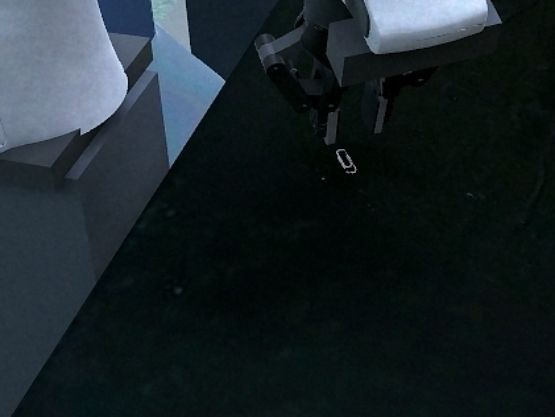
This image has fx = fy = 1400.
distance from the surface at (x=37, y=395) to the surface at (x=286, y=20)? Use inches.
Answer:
16.8 inches.
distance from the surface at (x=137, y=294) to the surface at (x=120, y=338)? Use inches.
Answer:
1.5 inches.
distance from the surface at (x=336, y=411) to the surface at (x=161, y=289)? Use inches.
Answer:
5.8 inches.
